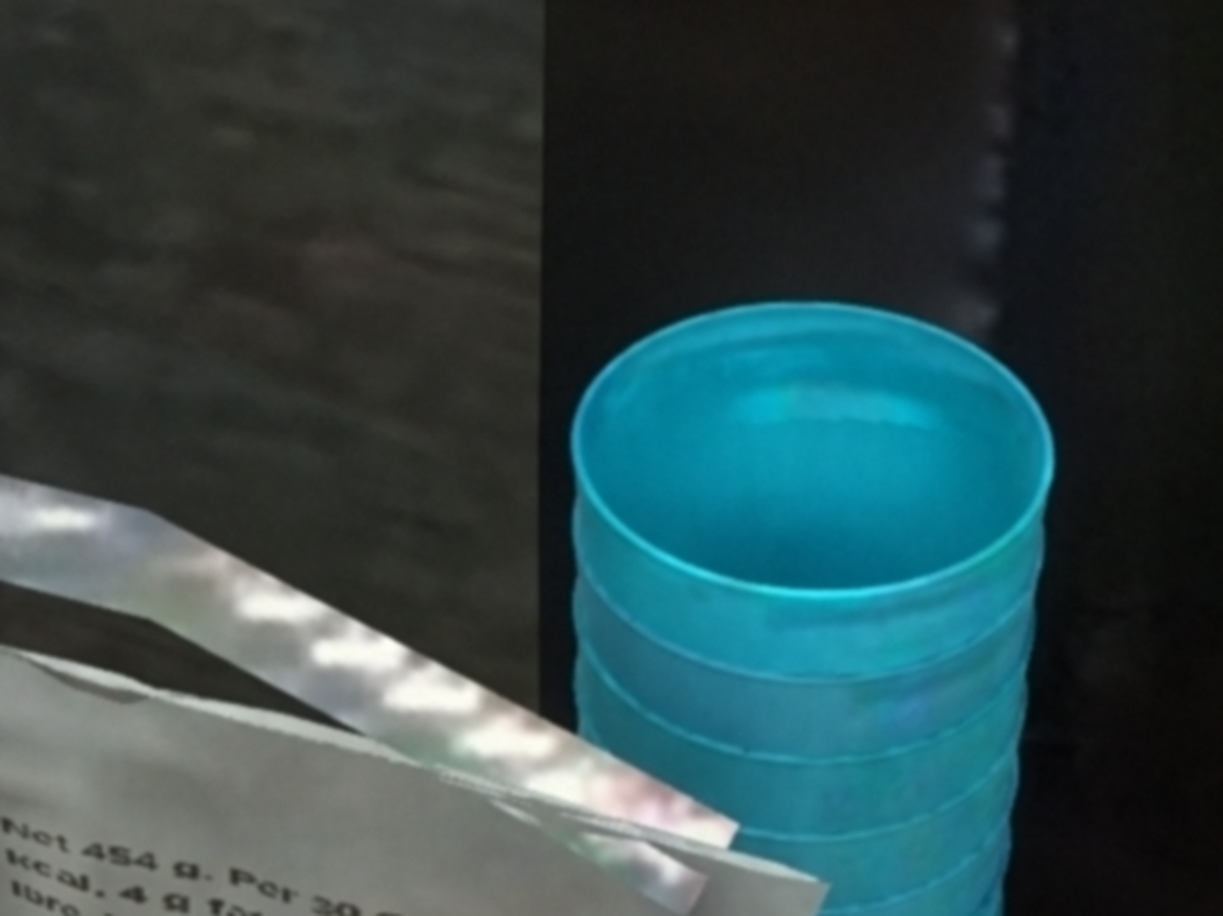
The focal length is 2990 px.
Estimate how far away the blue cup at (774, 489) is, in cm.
49.6
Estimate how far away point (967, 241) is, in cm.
84.4
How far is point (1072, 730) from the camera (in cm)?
93.7
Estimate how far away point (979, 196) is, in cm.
83.4
